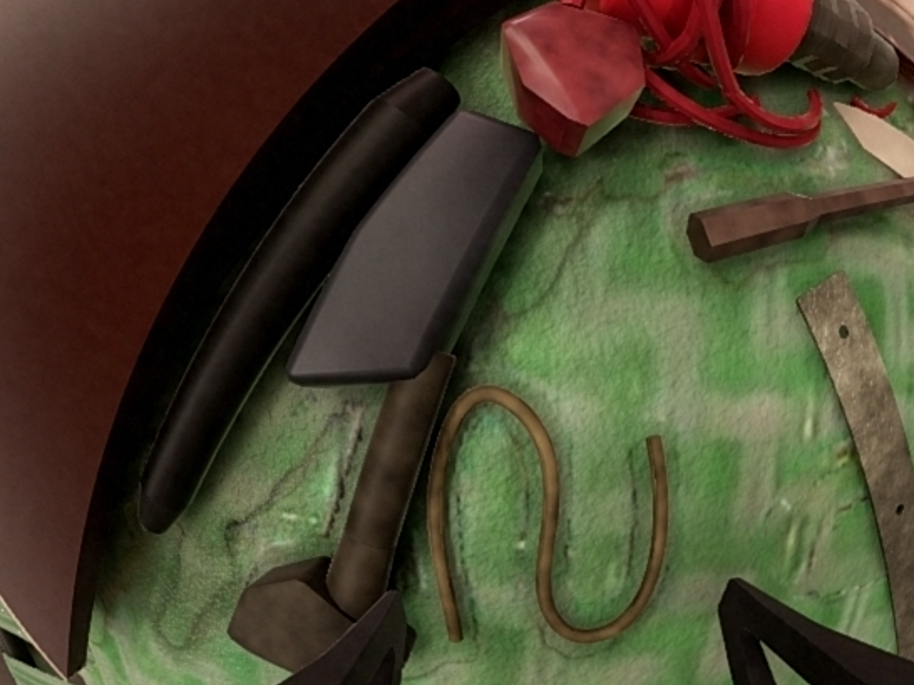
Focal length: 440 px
| the black tool handle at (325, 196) camera range | 10.7 cm |
| the point at (261, 126) left/right from fingers | 8.1 cm to the left |
| the rusty brown rod fingertip range | 14.0 cm |
| vertical error from the tool axis to the hammer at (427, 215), wrist view | 9.6 cm up |
| Tool tip up/down in camera frame to the point at (817, 347) | up |
| fingertip line-up move for the black tool handle | 6.7 cm to the left, then 10.3 cm up |
| L/R of the point at (156, 526) w.r.t. gripper | left |
| the point at (817, 347) approach depth from the gripper tips | 4.9 cm |
